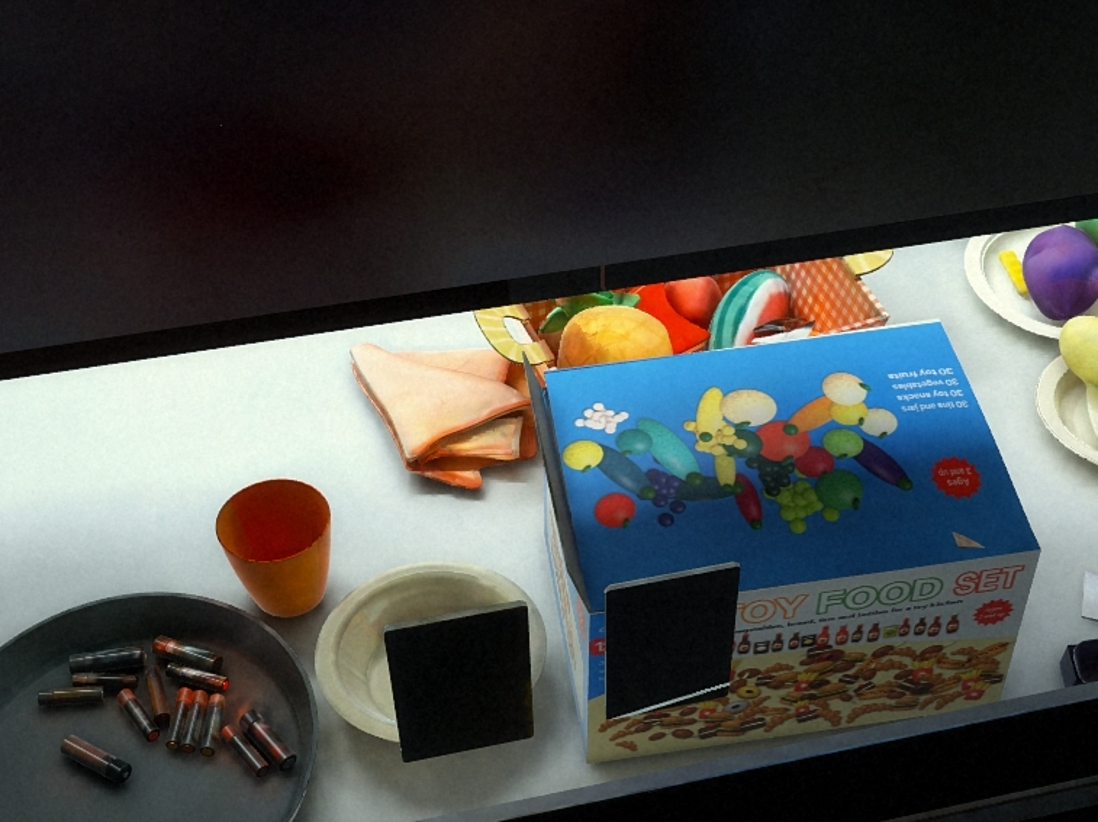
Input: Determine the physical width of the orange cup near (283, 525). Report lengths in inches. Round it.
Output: About 3 inches.
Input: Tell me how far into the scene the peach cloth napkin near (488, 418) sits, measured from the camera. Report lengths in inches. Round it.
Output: About 50 inches.
